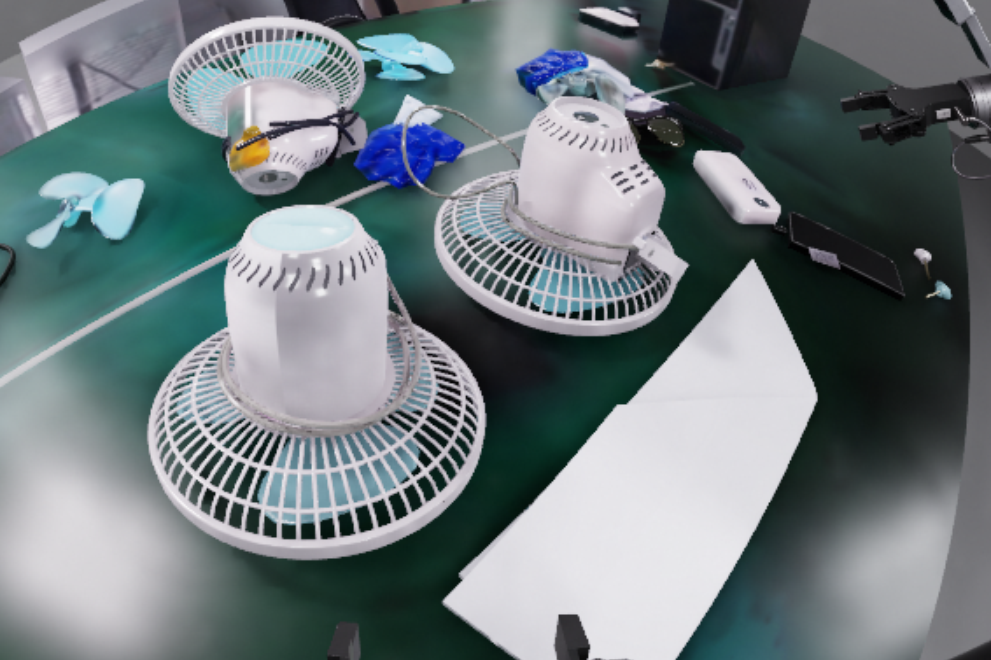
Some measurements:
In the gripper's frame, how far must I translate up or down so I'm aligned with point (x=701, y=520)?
down 2.4 centimeters
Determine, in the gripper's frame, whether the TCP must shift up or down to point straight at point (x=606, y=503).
down
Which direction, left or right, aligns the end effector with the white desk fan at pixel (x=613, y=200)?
right
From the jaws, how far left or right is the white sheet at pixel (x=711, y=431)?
right 18.0 centimeters
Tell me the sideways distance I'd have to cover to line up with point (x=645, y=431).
right 12.8 centimeters
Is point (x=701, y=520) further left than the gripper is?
no
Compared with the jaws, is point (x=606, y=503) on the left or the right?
right
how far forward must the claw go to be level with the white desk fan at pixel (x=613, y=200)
22.7 centimeters
